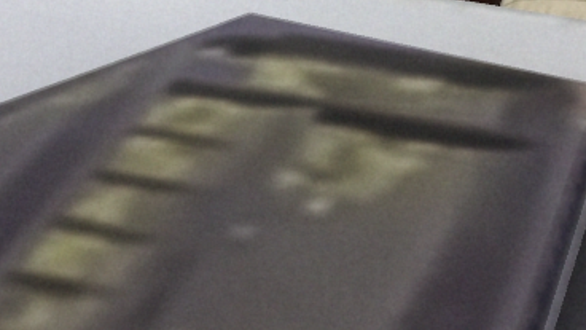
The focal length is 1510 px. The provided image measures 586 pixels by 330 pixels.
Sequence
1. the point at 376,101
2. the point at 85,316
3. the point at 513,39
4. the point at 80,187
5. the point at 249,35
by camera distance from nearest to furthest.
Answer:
the point at 85,316 → the point at 80,187 → the point at 376,101 → the point at 249,35 → the point at 513,39

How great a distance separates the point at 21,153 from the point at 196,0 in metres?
0.095

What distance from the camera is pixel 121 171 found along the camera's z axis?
0.775ft

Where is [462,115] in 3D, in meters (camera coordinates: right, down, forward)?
(0.028, -0.008, 0.252)

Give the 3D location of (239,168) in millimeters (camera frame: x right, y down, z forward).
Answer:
(-8, 1, 237)

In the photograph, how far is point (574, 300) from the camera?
237mm

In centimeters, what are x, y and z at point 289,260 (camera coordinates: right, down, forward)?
(-0.1, 1.4, 21.6)

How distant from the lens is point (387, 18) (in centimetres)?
32.0

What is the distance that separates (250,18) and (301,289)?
85 millimetres

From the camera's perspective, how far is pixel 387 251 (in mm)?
219

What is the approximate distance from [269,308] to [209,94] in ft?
0.199

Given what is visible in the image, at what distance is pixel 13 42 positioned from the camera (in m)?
0.309

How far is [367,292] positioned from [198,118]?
54 mm

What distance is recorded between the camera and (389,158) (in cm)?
24.0

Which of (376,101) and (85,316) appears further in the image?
(376,101)

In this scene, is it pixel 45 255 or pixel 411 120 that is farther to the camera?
pixel 411 120

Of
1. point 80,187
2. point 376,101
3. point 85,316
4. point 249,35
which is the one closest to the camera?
point 85,316

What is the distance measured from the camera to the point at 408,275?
21.4cm

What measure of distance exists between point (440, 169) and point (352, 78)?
32 millimetres

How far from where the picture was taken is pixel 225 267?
0.215 m

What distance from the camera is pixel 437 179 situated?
0.772ft

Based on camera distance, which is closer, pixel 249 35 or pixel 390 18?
pixel 249 35
